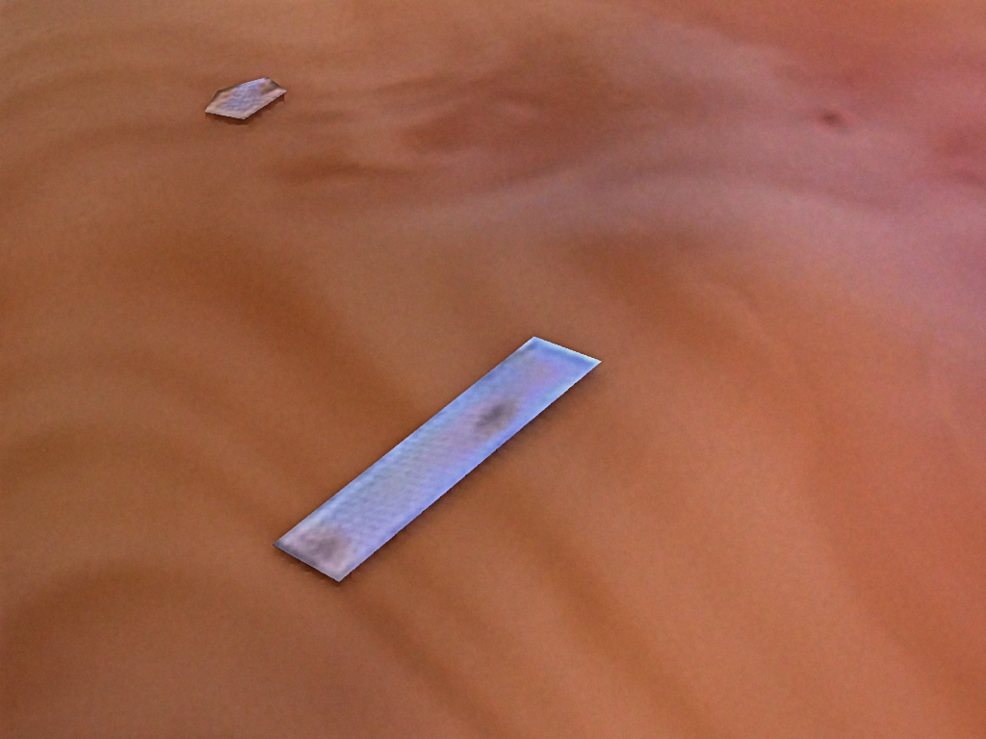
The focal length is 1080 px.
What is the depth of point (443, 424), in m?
0.17
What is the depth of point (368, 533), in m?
0.16
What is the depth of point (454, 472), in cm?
16.2
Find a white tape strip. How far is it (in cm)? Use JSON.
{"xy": [436, 441], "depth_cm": 16.7}
